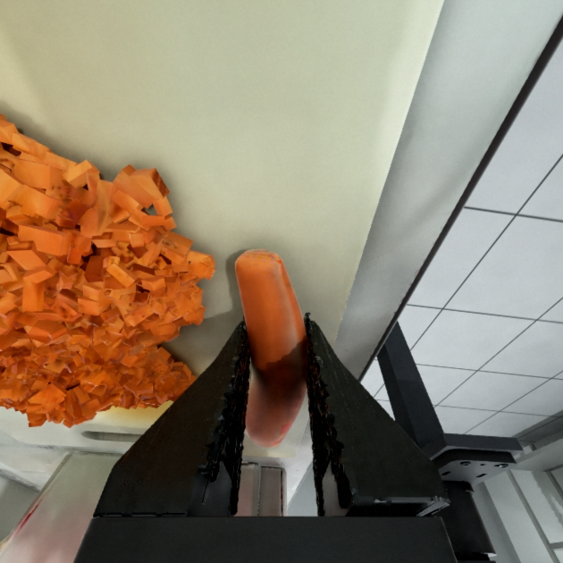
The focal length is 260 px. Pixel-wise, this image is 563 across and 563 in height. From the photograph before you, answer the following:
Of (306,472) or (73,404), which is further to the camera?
(306,472)

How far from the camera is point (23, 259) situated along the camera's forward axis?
9.1 centimetres

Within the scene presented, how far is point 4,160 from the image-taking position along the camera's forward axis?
86 mm

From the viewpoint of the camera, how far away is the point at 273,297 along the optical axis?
96mm

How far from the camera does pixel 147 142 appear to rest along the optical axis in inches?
3.53

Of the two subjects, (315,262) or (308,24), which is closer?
(308,24)

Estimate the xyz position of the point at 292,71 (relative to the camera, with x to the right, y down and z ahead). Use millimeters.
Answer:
(3, -61, 76)

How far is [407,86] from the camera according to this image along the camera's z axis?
0.078m

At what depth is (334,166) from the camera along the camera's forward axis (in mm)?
93

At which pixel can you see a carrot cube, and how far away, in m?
(182, 247), 0.110 m

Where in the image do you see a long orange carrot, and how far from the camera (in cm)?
[268, 334], 10.2 cm

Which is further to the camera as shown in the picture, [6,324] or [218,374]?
[6,324]

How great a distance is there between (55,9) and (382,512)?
0.151 metres

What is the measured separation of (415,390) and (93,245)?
441 mm

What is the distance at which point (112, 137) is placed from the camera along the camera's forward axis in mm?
89

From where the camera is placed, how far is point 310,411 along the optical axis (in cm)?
11.1

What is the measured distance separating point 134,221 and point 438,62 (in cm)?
11.6

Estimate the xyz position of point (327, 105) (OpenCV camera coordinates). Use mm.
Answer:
(14, -55, 82)

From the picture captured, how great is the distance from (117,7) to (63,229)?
0.228 ft
